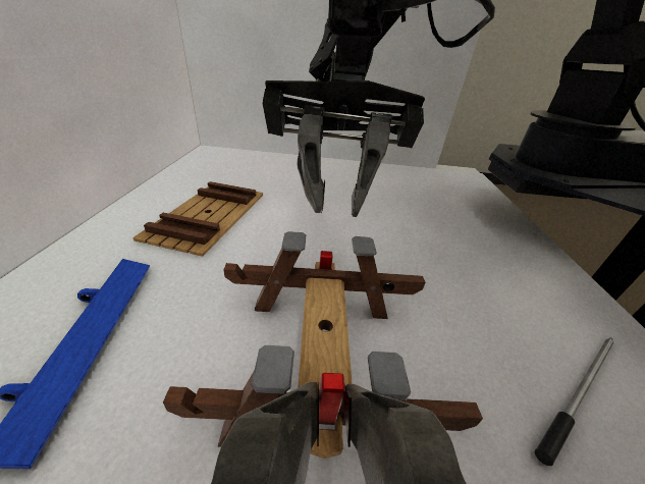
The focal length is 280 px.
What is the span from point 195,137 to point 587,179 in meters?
0.755

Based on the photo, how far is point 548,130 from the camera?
0.398 metres

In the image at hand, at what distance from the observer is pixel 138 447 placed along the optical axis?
7.49 inches

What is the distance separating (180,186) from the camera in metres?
0.514

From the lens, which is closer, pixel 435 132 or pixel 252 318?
pixel 252 318

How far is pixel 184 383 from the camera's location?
227 mm

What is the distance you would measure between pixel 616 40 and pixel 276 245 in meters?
0.479

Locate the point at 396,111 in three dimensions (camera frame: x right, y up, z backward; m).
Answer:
(0.073, 0.128, -0.279)

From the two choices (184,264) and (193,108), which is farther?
(193,108)

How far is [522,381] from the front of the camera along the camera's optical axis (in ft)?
0.827

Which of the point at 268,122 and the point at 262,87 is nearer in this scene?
the point at 268,122

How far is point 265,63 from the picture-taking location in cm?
60.4

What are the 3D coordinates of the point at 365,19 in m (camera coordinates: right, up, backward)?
(0.033, 0.172, -0.219)

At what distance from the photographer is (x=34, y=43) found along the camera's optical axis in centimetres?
31.0

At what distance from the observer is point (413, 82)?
605 millimetres

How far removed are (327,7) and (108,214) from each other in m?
0.537

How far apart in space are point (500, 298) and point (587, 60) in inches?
13.25
